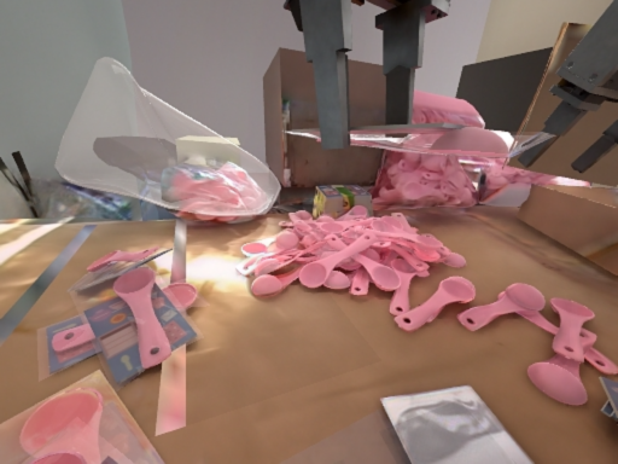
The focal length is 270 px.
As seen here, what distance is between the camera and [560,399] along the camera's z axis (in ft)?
0.677

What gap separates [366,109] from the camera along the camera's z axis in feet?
1.686

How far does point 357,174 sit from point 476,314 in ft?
1.149

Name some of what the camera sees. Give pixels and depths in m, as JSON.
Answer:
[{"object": "pink spoon", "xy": [559, 377], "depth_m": 0.212}]

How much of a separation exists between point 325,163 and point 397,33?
1.179 ft

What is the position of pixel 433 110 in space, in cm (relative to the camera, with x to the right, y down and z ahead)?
(25.1, -24.4, 54.2)

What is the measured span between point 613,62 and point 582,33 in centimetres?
40.6

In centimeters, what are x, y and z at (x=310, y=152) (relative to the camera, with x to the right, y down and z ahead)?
(0.3, -14.9, 51.0)

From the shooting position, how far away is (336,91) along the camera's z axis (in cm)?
13.1

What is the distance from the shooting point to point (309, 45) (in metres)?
0.133

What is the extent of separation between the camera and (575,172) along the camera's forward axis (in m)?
0.586

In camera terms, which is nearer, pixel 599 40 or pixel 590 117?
pixel 599 40

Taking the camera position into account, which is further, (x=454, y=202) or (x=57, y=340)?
(x=454, y=202)

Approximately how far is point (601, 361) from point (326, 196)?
38.6 centimetres

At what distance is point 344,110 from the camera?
0.444 ft

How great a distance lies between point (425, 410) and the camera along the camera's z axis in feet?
0.615

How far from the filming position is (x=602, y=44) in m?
0.228

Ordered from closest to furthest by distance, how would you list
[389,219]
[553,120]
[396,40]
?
[396,40] < [553,120] < [389,219]
